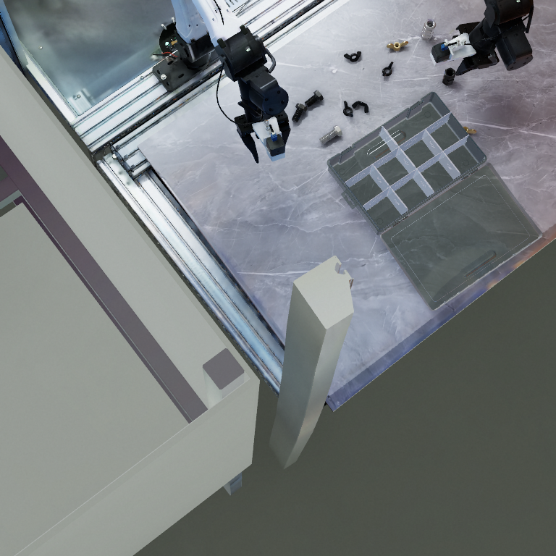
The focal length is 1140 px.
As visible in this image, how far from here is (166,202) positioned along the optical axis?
2.56m

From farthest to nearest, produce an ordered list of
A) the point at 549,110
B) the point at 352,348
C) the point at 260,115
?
the point at 549,110, the point at 352,348, the point at 260,115

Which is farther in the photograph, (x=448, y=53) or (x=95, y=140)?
(x=95, y=140)

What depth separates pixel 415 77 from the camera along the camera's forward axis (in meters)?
2.60

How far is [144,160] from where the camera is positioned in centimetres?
255.4

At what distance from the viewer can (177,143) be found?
2.54 meters

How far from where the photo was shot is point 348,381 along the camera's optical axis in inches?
94.95

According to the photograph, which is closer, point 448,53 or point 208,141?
point 448,53

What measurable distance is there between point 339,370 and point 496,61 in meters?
0.72

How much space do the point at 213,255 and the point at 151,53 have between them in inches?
19.14

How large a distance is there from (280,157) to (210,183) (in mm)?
271

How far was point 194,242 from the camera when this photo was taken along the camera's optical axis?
253.1 centimetres

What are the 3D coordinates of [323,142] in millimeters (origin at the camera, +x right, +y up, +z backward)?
(101, 302, -2534)

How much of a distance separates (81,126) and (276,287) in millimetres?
572

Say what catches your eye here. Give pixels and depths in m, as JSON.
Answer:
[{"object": "grey compartment container", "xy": [462, 234], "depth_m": 2.490}]

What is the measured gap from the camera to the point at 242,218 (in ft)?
8.19

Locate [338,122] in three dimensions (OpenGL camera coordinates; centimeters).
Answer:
(13.6, 34.9, -256.2)

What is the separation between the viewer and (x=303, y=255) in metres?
2.48
